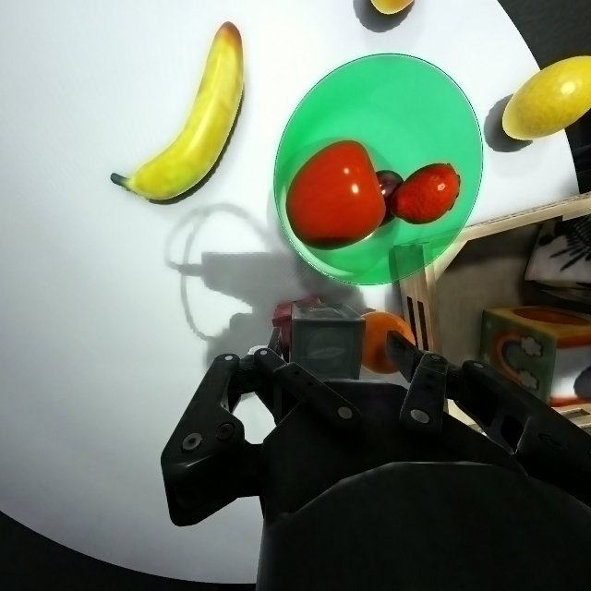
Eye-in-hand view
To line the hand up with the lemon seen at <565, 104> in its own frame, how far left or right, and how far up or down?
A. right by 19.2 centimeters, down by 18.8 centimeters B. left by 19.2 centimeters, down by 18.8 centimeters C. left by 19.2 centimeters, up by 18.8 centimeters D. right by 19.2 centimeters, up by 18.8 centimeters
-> D. right by 19.2 centimeters, up by 18.8 centimeters
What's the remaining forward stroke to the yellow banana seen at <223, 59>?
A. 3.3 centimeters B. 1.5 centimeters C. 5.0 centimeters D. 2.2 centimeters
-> C. 5.0 centimeters
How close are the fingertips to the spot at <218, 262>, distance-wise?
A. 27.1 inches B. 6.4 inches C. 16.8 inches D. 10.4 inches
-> B. 6.4 inches
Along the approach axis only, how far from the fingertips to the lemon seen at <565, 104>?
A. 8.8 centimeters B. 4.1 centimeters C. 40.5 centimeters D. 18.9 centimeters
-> B. 4.1 centimeters
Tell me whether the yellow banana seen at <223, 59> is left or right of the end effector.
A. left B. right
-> A. left
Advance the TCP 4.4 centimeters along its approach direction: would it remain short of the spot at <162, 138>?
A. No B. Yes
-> B. Yes
